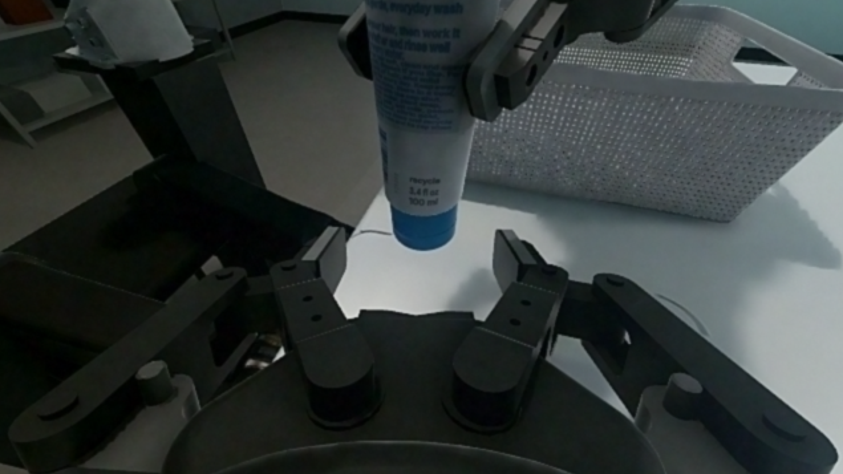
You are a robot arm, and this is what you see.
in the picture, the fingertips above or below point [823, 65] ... Below
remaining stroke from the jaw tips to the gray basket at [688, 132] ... 12 cm
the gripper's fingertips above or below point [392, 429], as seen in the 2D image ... Above
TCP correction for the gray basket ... Right by 21 cm, then up by 4 cm
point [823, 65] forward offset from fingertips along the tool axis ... 14 cm
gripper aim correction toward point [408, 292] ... Left by 1 cm, then down by 7 cm
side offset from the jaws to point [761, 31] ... Right by 34 cm
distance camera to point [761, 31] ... 33 cm
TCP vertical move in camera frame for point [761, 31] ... Up
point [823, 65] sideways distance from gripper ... Right by 31 cm
